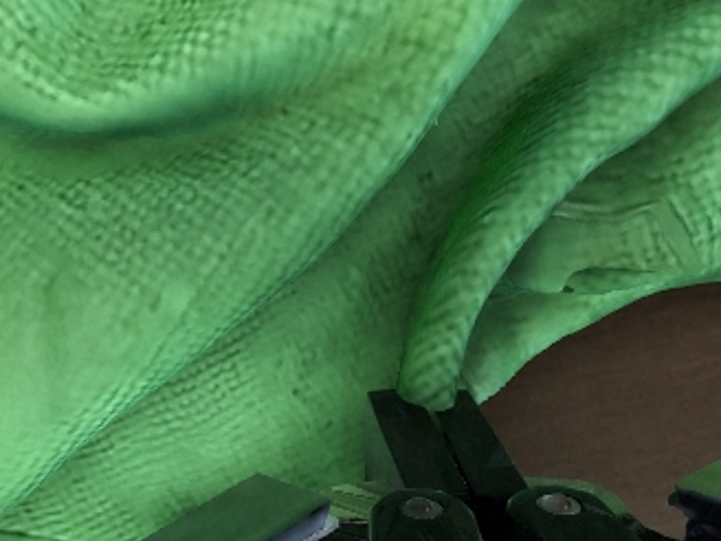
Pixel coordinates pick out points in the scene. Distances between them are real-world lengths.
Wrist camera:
Distance from the spot at column 16, row 484 to the spot at column 36, row 254? Spell it out.
thirty-seven millimetres
Depth-wise, which is further back, the spot at column 429, row 493 or the spot at column 682, row 210?
the spot at column 682, row 210
distance from the spot at column 682, row 210 to the spot at column 412, row 520? Spell it out.
seventy-six millimetres
Ranking the spot at column 412, row 520 and the spot at column 16, row 484 by distance from the camera, which comes out farther?
the spot at column 16, row 484
Would you say the spot at column 36, row 254 or the spot at column 451, row 185 is farther from the camera?
the spot at column 451, row 185
Work out how far the spot at column 407, row 223 is from the camera's viewpoint. Spell it out.
one hundred eighty-four millimetres
